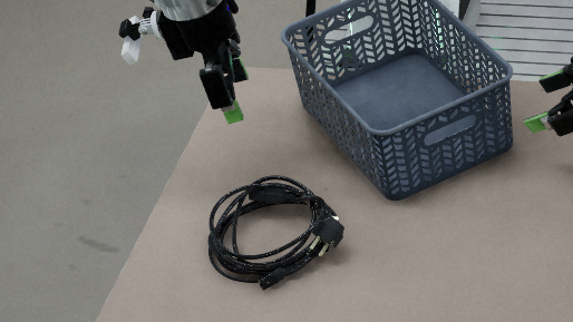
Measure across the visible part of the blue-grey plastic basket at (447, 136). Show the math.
Actual size ≈ 27.4 cm
Edge pixels: (318, 124), (489, 46)
Size in pixels = √((489 - 318)² + (124 - 46)²) = 188 px
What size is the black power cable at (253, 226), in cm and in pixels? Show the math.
Actual size ≈ 15.7 cm
Edge pixels: (211, 237), (325, 208)
Size in pixels = √((325 - 211)² + (237 - 208)²) = 118 px
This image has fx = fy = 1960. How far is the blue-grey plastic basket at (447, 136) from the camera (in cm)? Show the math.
Distance = focal length · actual size / size in pixels = 1960 · 27.4 / 188 = 285.7 cm
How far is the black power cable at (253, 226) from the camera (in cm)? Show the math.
Distance = focal length · actual size / size in pixels = 1960 · 15.7 / 118 = 260.8 cm
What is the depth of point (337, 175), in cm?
271.7
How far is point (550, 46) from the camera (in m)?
3.12
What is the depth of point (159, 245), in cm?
266.3
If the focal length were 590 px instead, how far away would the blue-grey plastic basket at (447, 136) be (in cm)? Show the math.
Distance = focal length · actual size / size in pixels = 590 · 27.4 / 188 = 86.0 cm
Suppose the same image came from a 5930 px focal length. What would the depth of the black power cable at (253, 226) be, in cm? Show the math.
Distance = focal length · actual size / size in pixels = 5930 · 15.7 / 118 = 789.0 cm
